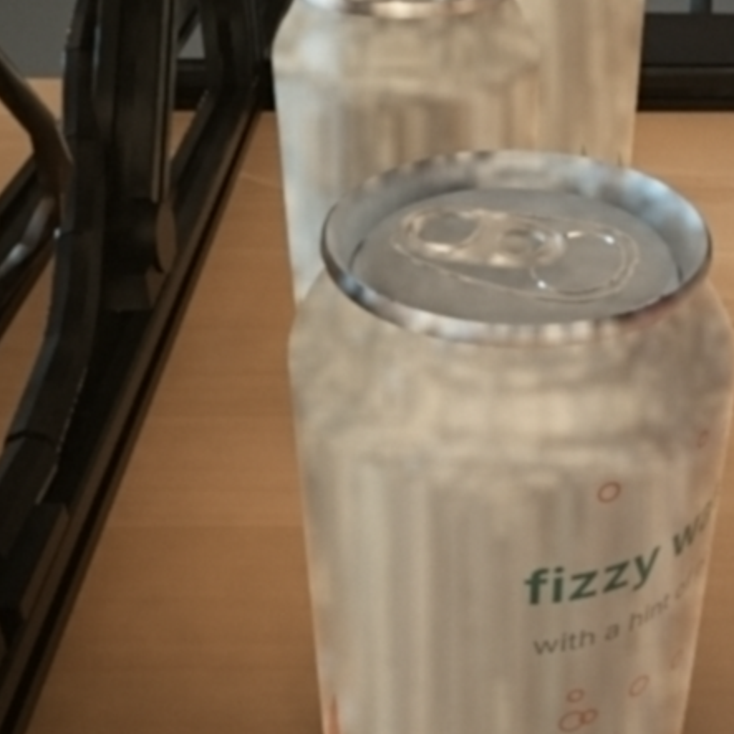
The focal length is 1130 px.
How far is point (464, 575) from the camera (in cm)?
14.8
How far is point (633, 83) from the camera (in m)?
0.379
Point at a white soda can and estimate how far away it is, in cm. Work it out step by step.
Position in the image: (456, 544)
Endpoints: (298, 473), (722, 473)
Span in the image = 722 − 298 = 424 px
Real span ≈ 6.0 cm
Depth = focal length × real span / span in the image = 1130 × 6.0 / 424 = 16.0 cm
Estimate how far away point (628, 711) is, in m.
0.169
